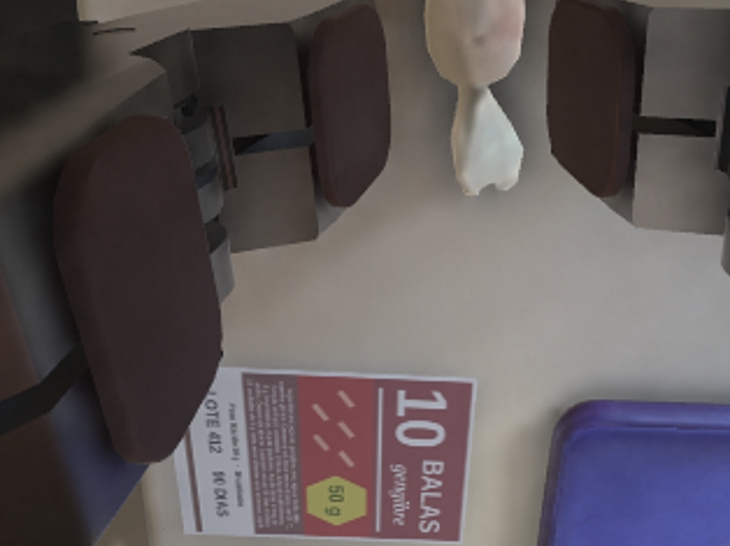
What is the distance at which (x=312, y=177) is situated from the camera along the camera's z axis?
0.371 ft

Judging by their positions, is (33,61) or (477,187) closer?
(33,61)

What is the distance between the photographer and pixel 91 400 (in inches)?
2.52

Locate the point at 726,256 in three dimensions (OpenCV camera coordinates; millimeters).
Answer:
(50, -2, 100)

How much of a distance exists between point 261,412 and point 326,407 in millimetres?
20

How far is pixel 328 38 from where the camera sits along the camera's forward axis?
0.108 metres

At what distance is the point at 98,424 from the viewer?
6.5 cm

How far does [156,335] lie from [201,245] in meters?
0.013

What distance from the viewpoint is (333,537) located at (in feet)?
0.824

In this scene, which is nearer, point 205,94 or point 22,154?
point 22,154

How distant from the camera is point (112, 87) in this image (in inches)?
2.72

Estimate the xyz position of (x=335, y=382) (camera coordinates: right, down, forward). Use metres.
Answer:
(-0.008, 0.032, 0.221)

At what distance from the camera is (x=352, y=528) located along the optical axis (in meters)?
0.248

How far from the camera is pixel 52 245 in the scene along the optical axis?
0.059 meters

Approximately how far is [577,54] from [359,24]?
0.117ft

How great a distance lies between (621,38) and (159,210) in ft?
0.229

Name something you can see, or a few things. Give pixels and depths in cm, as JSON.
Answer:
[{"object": "red label card", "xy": [396, 426], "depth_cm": 22.7}]

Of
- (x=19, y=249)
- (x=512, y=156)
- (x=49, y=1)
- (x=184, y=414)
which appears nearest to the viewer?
(x=19, y=249)
